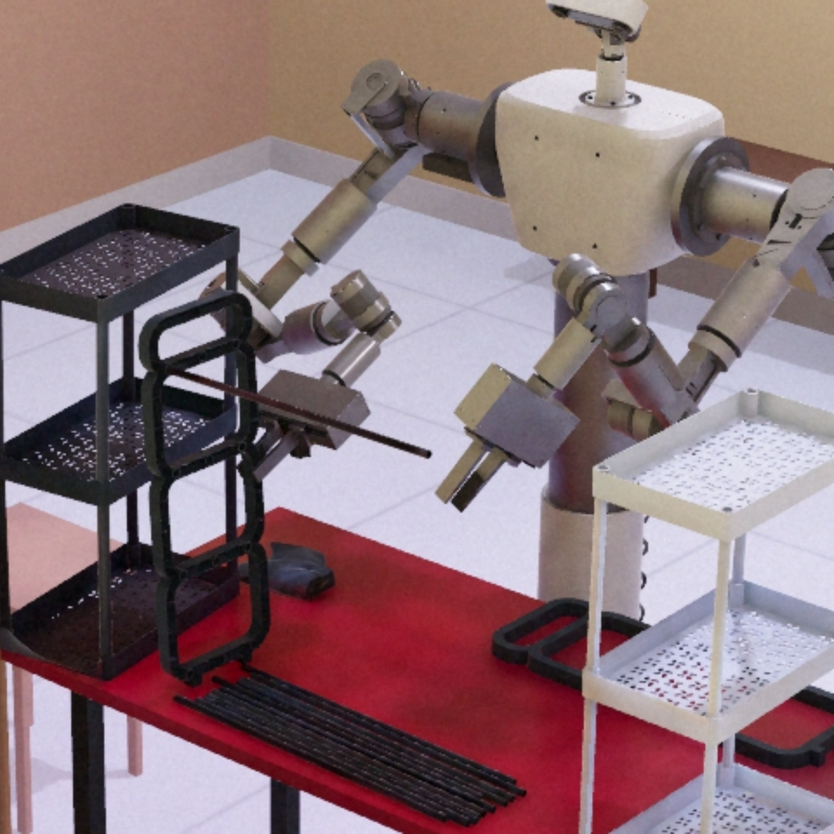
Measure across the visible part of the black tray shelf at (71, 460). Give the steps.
Physical size ≈ 68.6 cm
Edges: (28, 656), (129, 203)
Size in pixels = √((129 - 28)² + (656 - 203)²) = 464 px
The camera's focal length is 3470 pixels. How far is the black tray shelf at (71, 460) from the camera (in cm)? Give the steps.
Distance = focal length × physical size / size in pixels = 3470 × 68.6 / 464 = 513.0 cm
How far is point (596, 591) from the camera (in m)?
4.333
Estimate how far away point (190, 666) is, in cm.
499.1
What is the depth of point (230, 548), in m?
4.993
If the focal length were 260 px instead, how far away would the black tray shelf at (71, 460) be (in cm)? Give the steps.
Distance = focal length × physical size / size in pixels = 260 × 68.6 / 464 = 38.4 cm
